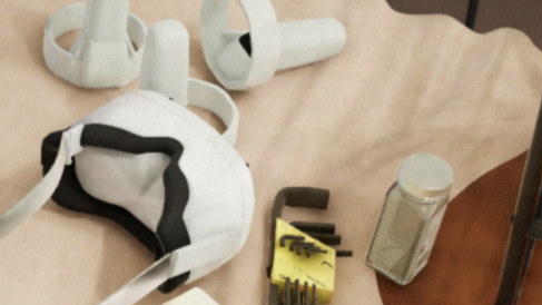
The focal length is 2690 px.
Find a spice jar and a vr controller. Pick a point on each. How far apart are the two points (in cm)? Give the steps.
Spice jar: at (412, 230), depth ≈ 215.1 cm
Vr controller: at (173, 78), depth ≈ 221.6 cm
Difference in the image plane ≈ 23.2 cm
Depth difference = 221.6 − 215.1 = 6.5 cm
Straight-line distance = √(difference in the image plane² + depth difference²) = √(23.2² + 6.5²) = 24.1 cm
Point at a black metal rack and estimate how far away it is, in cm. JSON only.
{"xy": [525, 220], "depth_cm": 204.0}
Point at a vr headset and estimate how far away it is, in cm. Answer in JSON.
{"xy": [130, 183], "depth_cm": 215.9}
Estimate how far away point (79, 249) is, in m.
2.174
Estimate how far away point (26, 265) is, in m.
2.153
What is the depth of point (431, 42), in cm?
241.3
